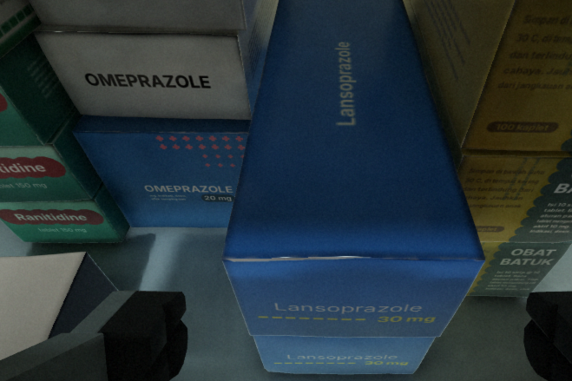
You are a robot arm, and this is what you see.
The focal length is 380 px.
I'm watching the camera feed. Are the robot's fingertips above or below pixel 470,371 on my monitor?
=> In the photo, the robot's fingertips are above pixel 470,371.
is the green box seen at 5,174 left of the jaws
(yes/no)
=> yes
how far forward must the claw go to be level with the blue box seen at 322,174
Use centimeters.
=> In the gripper's forward direction, the gap from the tips to the blue box seen at 322,174 measures 4.7 cm.
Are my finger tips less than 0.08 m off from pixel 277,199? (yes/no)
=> yes
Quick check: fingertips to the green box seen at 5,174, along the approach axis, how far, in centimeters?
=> Along the gripper's pointing direction, the green box seen at 5,174 lies ahead of the fingertips by 11.0 cm.
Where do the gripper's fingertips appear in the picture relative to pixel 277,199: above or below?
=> The gripper's fingertips appear below pixel 277,199 in the picture.
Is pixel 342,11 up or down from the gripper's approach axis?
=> For pointing at pixel 342,11, the required vertical shift in gripper coordinates is up.
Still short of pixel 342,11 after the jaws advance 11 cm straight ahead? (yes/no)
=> yes
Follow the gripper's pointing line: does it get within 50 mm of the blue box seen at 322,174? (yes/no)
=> yes
